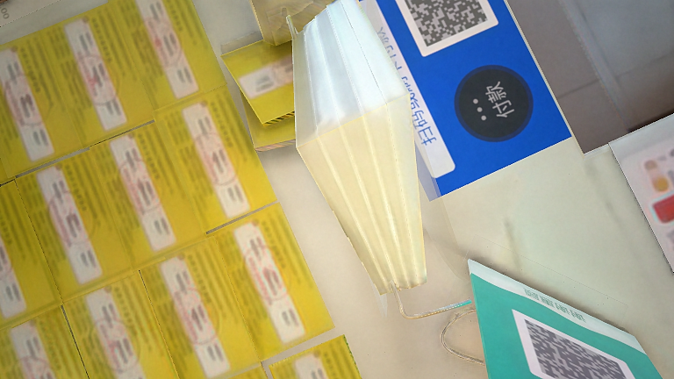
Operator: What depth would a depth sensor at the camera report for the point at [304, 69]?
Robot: around 24.9 centimeters
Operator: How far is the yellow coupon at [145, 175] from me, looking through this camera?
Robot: around 36.8 centimeters
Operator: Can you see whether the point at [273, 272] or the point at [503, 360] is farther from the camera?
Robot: the point at [273, 272]
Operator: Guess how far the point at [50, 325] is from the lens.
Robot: around 35.8 centimeters
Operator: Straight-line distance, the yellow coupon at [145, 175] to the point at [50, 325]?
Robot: around 11.7 centimeters
